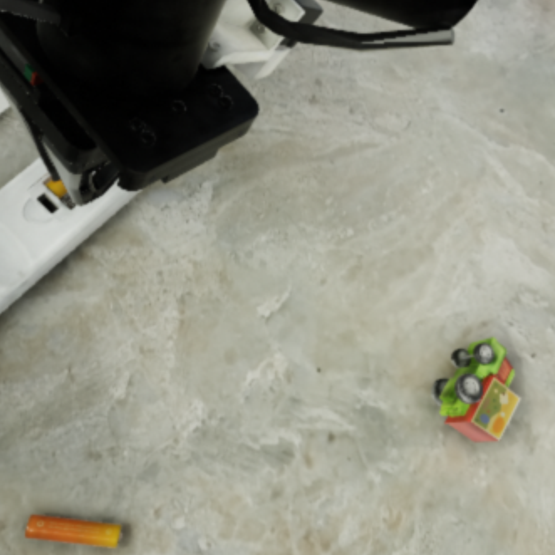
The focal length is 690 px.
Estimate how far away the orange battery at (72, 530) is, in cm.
31.6
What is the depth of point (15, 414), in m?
0.35
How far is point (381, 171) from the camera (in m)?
0.44
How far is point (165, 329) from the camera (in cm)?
37.8
